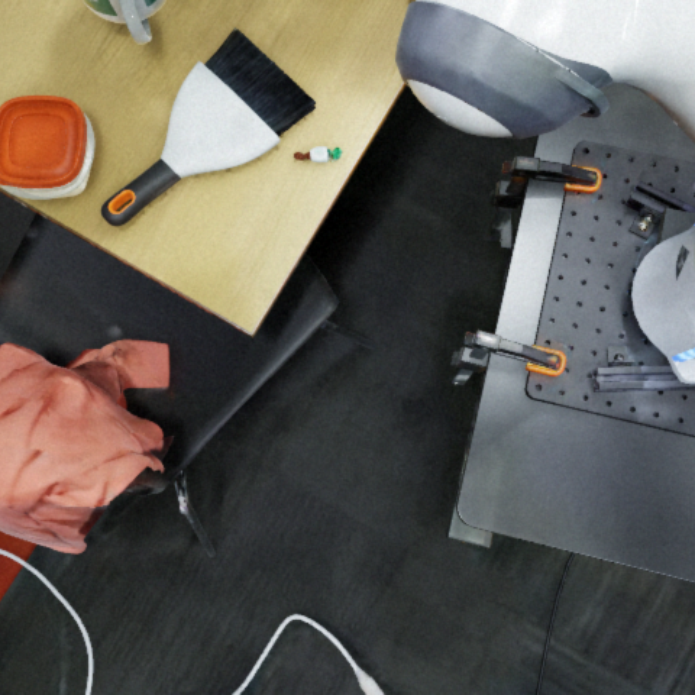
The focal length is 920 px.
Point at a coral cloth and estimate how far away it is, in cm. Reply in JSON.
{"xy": [42, 416], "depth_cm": 106.5}
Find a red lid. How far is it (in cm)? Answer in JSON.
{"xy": [23, 126], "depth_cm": 109.6}
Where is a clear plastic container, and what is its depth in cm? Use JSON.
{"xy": [73, 188], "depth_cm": 109.4}
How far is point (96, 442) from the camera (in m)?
1.053
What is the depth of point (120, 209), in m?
1.156
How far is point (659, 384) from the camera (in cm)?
97.7
